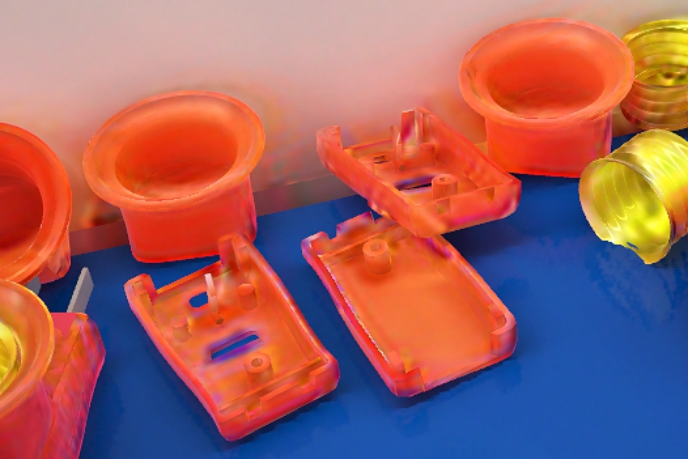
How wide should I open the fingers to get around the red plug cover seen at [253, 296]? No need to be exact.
~0.03 m
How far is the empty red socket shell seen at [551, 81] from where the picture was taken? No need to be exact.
~0.41 m
